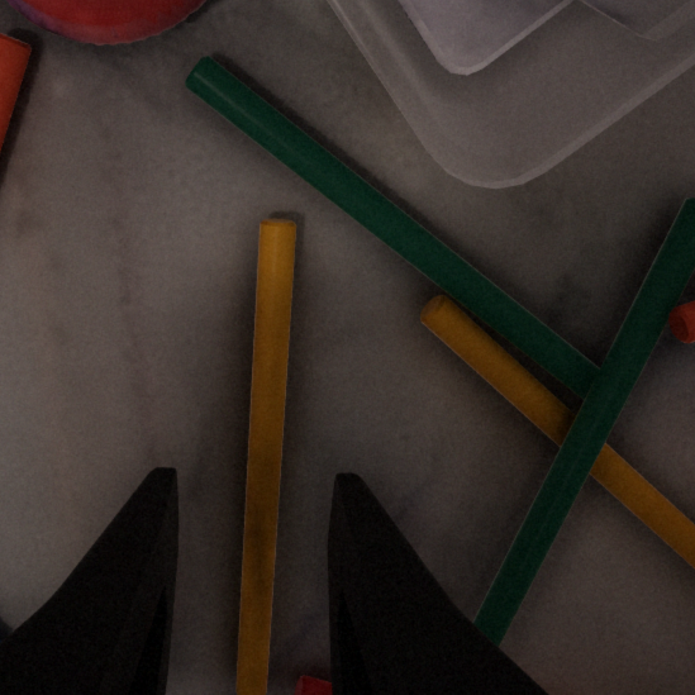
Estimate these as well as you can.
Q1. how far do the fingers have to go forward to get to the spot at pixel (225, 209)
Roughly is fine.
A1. About 2 centimeters along the axis.

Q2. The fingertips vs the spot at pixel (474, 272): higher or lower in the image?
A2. The fingertips are lower in the image.

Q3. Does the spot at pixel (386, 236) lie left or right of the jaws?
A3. Should be right.

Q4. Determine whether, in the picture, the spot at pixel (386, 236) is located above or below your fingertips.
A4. The spot at pixel (386, 236) appears above the fingertips in the picture.

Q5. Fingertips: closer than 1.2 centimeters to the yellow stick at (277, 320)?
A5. no

